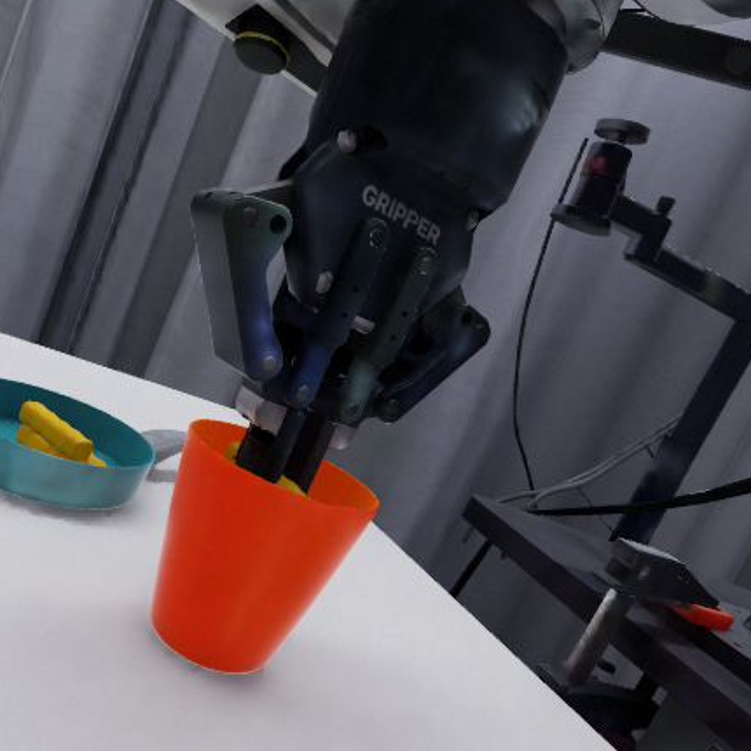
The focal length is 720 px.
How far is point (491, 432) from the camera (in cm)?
161.9
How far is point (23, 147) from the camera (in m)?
1.048
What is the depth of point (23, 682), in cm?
22.1
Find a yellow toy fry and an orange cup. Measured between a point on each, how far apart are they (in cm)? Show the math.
Yellow toy fry: pixel (30, 418), depth ≈ 39.0 cm
Orange cup: pixel (234, 606), depth ≈ 25.4 cm
Difference across the image ≈ 14.2 cm
Depth difference = 39.0 - 25.4 = 13.6 cm
Total distance = √(difference across the image² + depth difference²) = √(14.2² + 13.6²) = 19.7 cm
